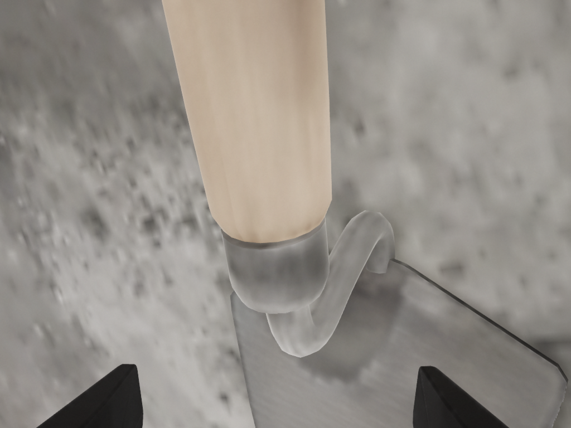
[request] For my depth test, please say which of the spot at <199, 24> and the spot at <374, 281> is the farther object. Reply in plain English.
[reply] Looking at the spot at <199, 24> and the spot at <374, 281>, the one further back is the spot at <374, 281>.
[request] Is it more than 0.2m from the camera to the spot at <261, 193>? Return a boolean.
[reply] false
[request] In this picture, how far from the camera is the spot at <116, 414>? Reply in plain English.
[reply] Seen from the camera, the spot at <116, 414> lies at a depth of 0.097m.
[request] For the log: distance between the spot at <116, 414> and the spot at <392, 322>? Reply in plain English.
[reply] Taking depth into account, the spot at <116, 414> and the spot at <392, 322> are 0.107m apart.
[request] How far does the spot at <533, 407> lie from the point of view of this shot? Reply in plain English.
[reply] The spot at <533, 407> is at a depth of 0.168m.
[request] the camera and the spot at <392, 322> less than 0.077m apart? Return a boolean.
[reply] false
